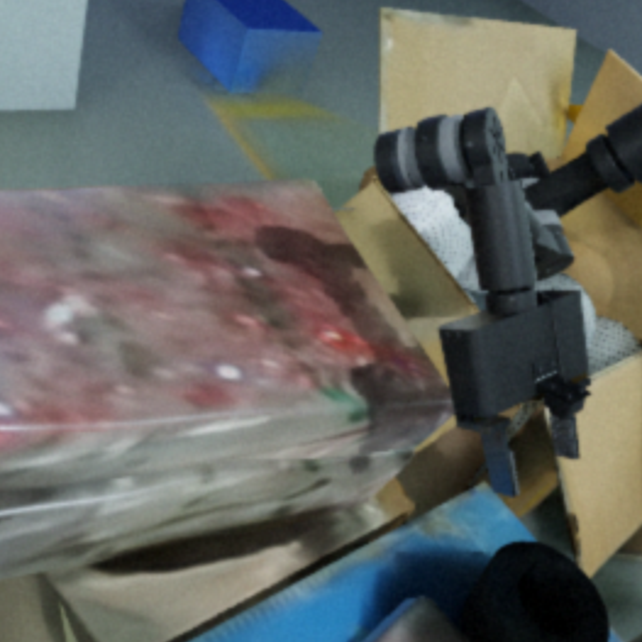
the mottled rectangular slab @ (x=15, y=338)–the black cylinder @ (x=523, y=584) distance	0.522 metres.
the spot at (x=238, y=223)–the spot at (x=1, y=508) distance	0.404 metres.
the spot at (x=211, y=443)–the spot at (x=135, y=633) distance	0.185 metres.
the spot at (x=506, y=81)–the spot at (x=465, y=313) distance	0.601 metres.
camera-to-mottled rectangular slab @ (x=15, y=338) distance	0.573 metres.
less depth (the black cylinder @ (x=523, y=584) vs the spot at (x=465, y=313))	The black cylinder @ (x=523, y=584).
the spot at (x=238, y=223) vs the spot at (x=135, y=633) farther	The spot at (x=238, y=223).
